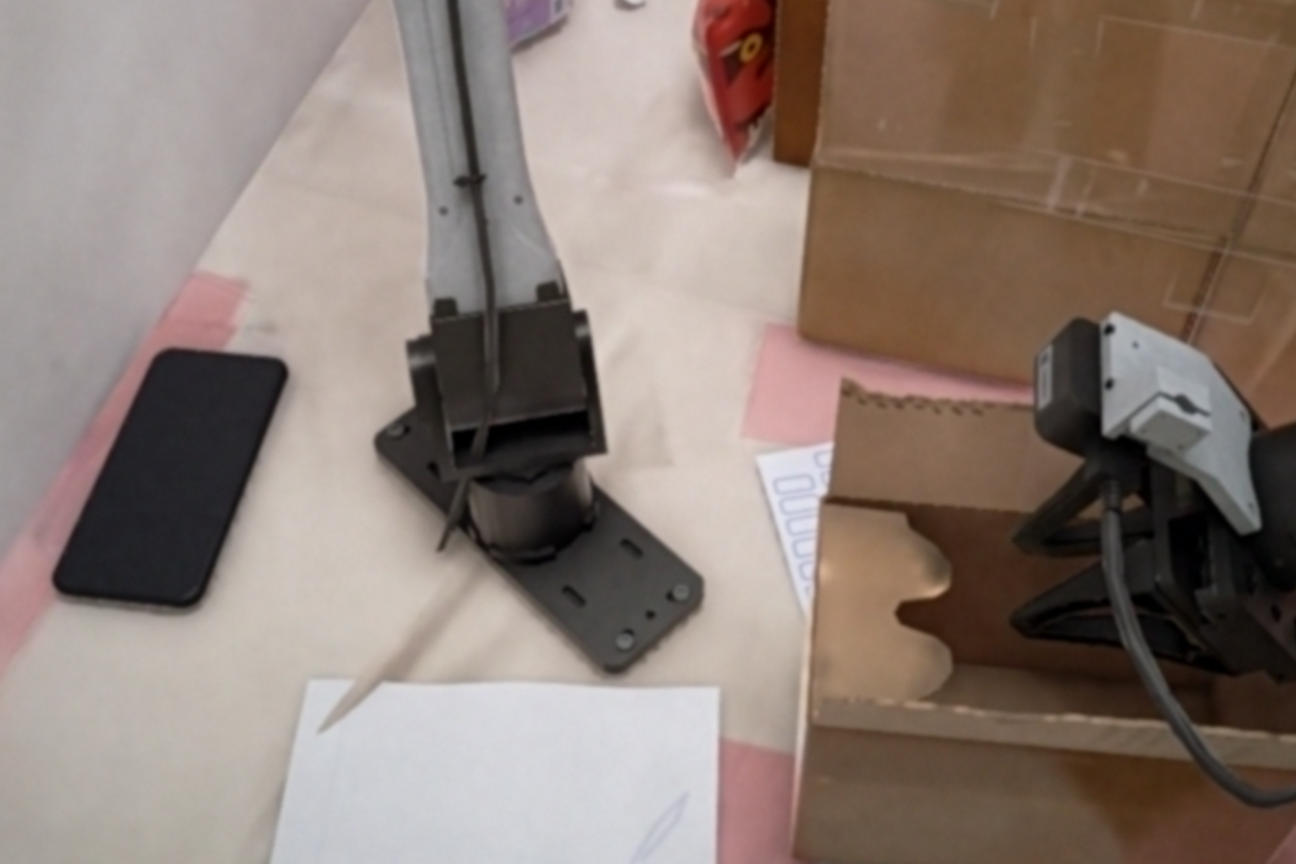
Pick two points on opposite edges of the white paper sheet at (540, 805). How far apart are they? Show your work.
Real span ≈ 20.1 cm
Edge pixels: (283, 800), (715, 810)
Apparent span = sqrt((715 - 283)^2 + (810 - 800)^2) = 432 px
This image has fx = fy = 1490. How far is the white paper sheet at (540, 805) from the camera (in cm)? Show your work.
Depth = focal length * real span / apparent span = 1490 * 20.1 / 432 = 69.3 cm
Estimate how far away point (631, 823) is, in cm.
68.7
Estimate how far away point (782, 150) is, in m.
0.967
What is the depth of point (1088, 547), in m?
0.590
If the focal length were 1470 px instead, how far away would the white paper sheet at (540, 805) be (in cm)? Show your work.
Depth = focal length * real span / apparent span = 1470 * 20.1 / 432 = 68.4 cm
